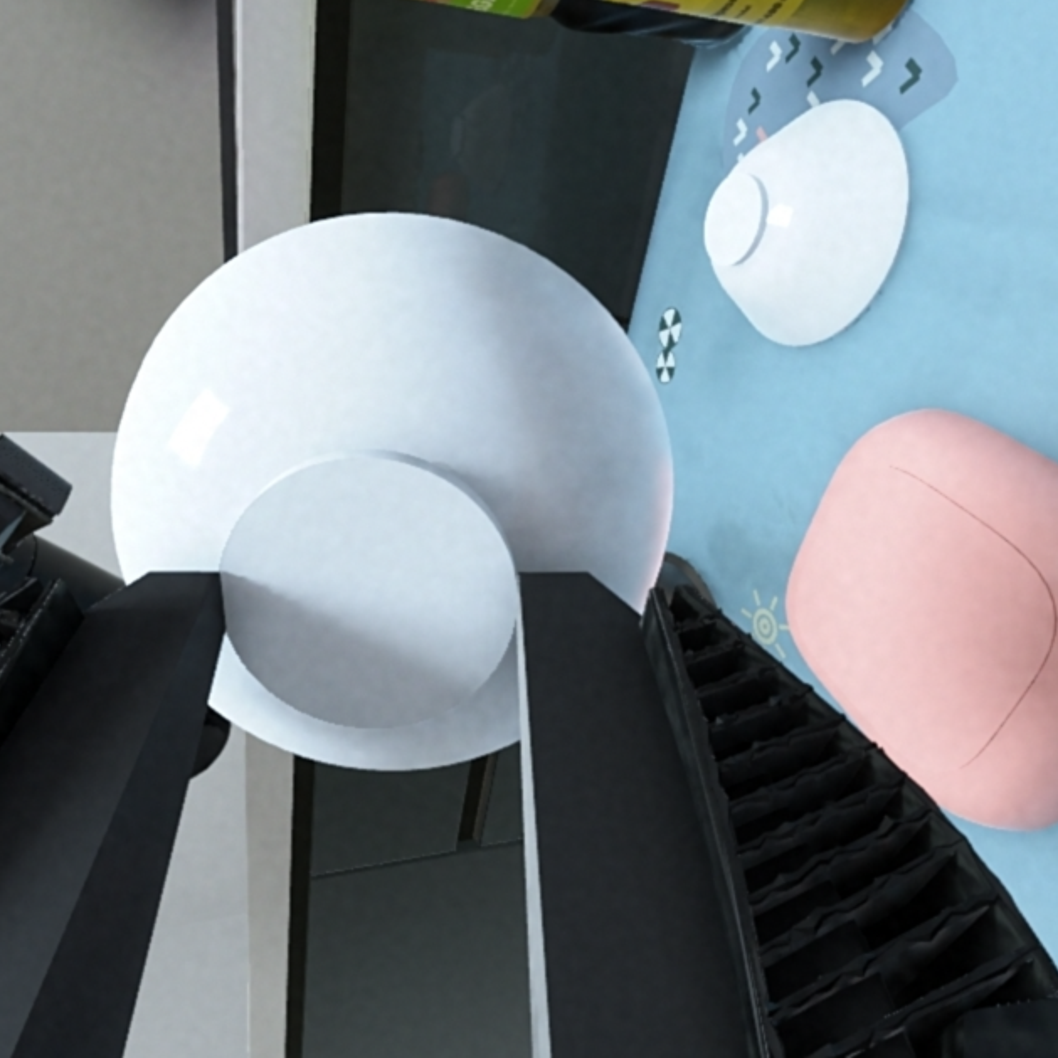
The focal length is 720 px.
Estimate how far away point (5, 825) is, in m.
0.066
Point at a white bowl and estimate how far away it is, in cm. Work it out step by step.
Pixel: (816, 185)
Edge pixels: (750, 151), (883, 284)
Apparent size = sqrt((883 - 750)^2 + (284 - 151)^2) = 188 px
True size: about 8.4 cm
Depth = focal length * true size / apparent size = 720 * 8.4 / 188 = 32.2 cm
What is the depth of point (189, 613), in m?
0.087
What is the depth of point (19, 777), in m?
0.069
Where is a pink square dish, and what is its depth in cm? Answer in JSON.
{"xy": [981, 592], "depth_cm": 23.5}
